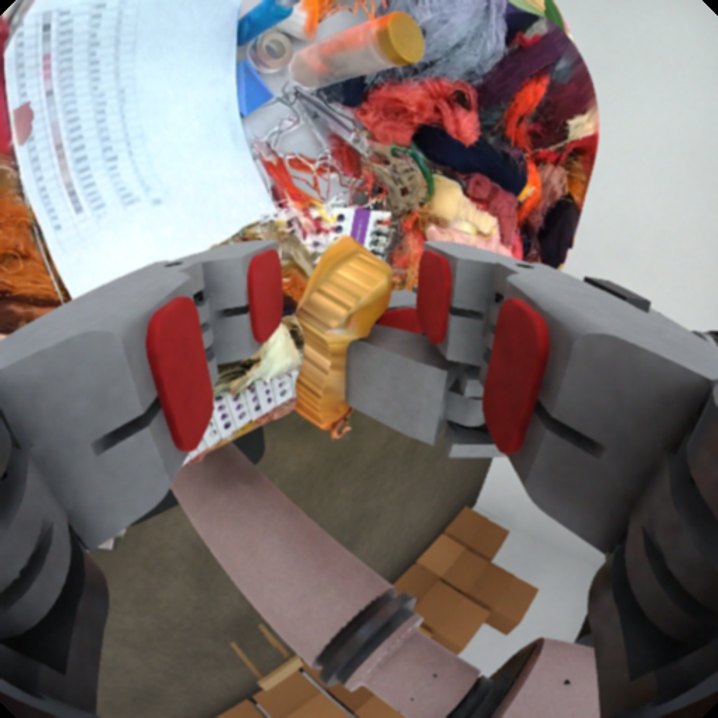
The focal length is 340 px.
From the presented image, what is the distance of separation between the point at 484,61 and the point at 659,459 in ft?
1.63

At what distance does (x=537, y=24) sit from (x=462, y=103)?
170 millimetres

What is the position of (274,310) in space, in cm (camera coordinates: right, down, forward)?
(-3.2, -1.8, 12.4)

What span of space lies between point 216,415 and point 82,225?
246 millimetres

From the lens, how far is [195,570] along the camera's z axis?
3.940 ft

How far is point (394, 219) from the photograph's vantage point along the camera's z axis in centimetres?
43.1

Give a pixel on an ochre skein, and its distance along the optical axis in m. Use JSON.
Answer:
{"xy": [326, 305], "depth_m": 0.116}

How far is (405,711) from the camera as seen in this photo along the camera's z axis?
0.23m

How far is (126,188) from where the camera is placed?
21.6cm

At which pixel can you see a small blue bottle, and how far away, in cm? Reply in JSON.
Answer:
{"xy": [250, 23], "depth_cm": 19.5}

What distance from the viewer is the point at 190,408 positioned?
0.211ft

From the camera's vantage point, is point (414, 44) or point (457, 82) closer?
point (414, 44)

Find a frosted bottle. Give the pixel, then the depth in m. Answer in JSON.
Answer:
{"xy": [306, 69], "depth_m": 0.270}

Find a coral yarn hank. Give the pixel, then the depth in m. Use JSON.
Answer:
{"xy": [379, 119], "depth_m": 0.380}

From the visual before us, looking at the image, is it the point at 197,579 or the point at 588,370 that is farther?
the point at 197,579

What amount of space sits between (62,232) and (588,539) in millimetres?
322

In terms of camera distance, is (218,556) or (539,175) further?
(539,175)

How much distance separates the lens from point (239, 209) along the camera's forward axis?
0.28 metres

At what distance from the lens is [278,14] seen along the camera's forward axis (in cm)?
18.3

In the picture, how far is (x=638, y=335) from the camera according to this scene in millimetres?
40

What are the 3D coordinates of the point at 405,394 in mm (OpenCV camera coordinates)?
(18, 14, 130)
